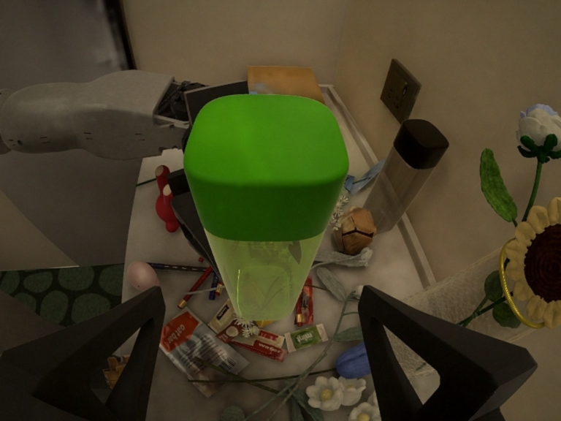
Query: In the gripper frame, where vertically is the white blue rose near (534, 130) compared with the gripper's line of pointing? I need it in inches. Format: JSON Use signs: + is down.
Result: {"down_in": -3.3}
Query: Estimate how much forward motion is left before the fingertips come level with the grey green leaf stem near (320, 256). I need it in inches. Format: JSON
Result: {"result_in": 9.3}
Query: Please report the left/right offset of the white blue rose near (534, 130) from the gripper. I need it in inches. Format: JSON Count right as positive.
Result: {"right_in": 7.4}
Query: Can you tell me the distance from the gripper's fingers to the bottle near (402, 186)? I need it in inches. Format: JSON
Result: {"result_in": 11.2}
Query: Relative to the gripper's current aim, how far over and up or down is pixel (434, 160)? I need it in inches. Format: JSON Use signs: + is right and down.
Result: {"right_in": 8.3, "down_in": -0.9}
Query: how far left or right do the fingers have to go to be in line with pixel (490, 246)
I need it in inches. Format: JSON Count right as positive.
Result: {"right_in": 11.1}
